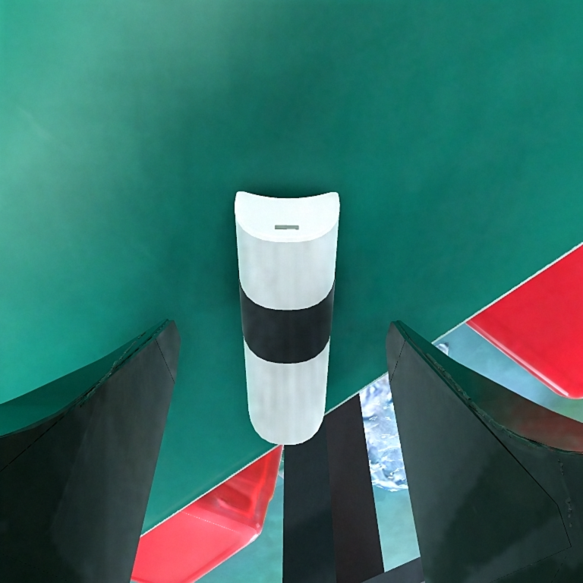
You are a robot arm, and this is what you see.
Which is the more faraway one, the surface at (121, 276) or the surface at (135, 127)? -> The surface at (121, 276) is more distant.
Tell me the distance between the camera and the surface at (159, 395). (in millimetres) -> It's 133 mm away.
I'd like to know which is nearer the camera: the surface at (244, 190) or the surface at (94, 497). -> The surface at (94, 497) is nearer the lens.
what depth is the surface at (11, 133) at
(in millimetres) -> 123 mm from the camera.
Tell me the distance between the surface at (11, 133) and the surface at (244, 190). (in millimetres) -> About 58 mm, straight-line.
